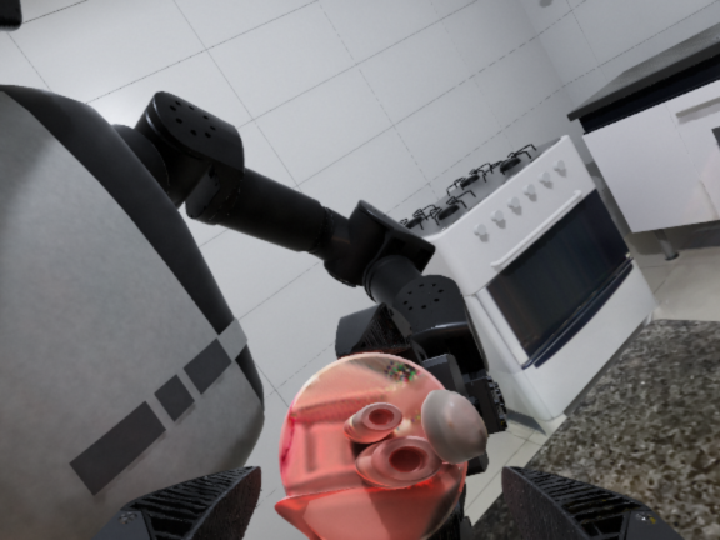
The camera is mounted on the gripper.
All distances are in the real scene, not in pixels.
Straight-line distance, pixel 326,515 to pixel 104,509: 16.3 centimeters.
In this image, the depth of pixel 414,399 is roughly 19.1 centimeters.
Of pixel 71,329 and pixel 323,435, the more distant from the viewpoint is pixel 71,329.
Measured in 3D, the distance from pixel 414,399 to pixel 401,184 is 198.6 centimeters.
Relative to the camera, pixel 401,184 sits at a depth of 211.4 centimeters.
